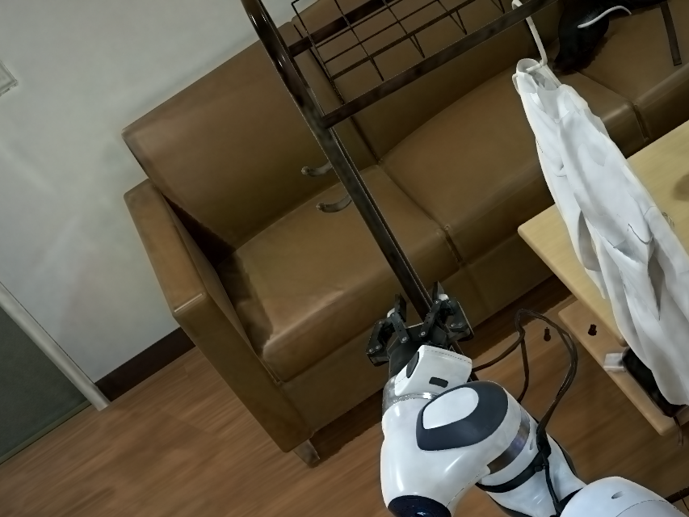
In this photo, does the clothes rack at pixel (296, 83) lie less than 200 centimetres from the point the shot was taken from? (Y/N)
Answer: Y
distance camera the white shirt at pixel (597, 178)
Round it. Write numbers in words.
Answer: one hundred forty centimetres
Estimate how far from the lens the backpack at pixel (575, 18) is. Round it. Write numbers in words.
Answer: three hundred centimetres
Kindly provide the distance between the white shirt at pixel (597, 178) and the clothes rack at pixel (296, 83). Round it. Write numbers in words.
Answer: forty-two centimetres
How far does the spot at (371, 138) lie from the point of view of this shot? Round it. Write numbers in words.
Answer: three hundred nineteen centimetres
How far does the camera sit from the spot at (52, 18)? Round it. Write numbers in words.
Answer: two hundred ninety-nine centimetres
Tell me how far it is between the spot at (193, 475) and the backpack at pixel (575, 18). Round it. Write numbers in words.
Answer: one hundred seventy-two centimetres
